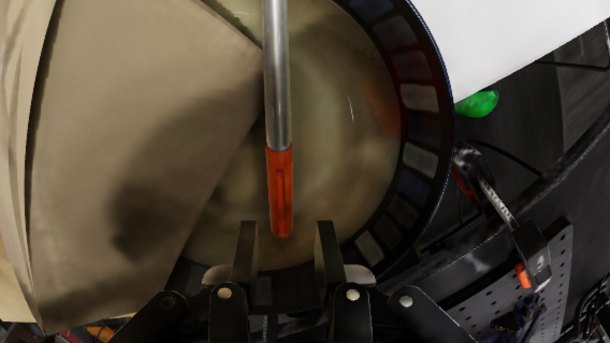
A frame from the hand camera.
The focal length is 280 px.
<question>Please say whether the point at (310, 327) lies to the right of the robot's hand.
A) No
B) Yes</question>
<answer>B) Yes</answer>
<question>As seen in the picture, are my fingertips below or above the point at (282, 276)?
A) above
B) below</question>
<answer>A) above</answer>
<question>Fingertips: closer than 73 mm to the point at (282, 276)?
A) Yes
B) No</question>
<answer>A) Yes</answer>
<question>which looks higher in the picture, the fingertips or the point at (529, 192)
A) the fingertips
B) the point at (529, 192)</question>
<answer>B) the point at (529, 192)</answer>
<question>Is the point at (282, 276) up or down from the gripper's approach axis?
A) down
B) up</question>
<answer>A) down</answer>
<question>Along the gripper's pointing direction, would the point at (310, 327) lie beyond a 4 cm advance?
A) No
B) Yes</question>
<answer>A) No</answer>
